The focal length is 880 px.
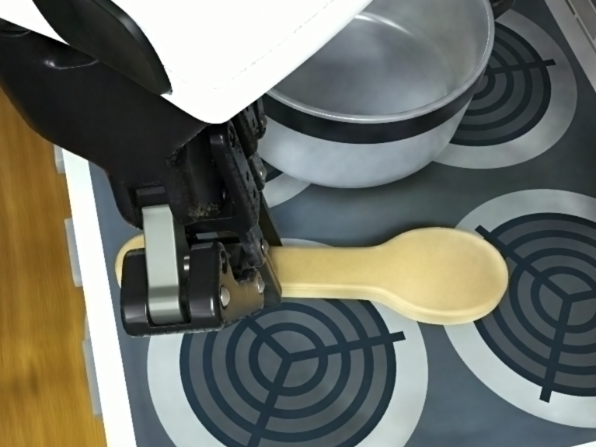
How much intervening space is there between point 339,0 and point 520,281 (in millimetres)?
282

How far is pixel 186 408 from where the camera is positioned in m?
0.354

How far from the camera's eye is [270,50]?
0.438ft

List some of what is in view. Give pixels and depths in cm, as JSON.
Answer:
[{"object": "wooden spoon", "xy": [449, 259], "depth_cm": 34.3}]

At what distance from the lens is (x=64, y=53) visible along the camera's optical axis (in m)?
0.189

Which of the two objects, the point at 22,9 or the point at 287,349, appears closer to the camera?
the point at 22,9

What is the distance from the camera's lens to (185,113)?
207 mm

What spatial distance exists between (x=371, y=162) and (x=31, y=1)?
250mm

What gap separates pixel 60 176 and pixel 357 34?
2.092 ft

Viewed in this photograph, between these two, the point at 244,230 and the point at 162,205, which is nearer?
the point at 162,205

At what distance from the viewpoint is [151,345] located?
1.204ft

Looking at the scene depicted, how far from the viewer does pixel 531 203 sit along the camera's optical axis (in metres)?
0.420

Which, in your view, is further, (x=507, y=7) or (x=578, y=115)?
(x=578, y=115)

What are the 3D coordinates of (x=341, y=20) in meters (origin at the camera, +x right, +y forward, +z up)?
(0.007, 0.141, 0.032)

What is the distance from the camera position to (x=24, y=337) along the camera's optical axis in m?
0.911

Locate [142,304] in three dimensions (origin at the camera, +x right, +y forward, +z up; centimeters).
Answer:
(-4.1, 23.1, -2.1)

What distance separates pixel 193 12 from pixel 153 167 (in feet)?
0.315

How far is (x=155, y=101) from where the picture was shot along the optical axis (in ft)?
0.657
